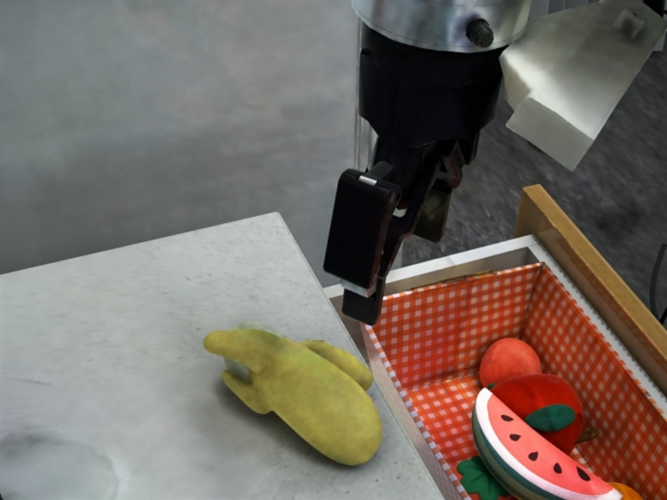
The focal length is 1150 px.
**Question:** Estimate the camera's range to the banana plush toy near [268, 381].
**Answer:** 28.8 inches.

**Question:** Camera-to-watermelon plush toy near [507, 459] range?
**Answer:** 33.4 inches.

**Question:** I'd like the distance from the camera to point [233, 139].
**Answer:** 38.1 inches.

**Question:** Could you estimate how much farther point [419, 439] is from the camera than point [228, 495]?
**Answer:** 5.8 inches.

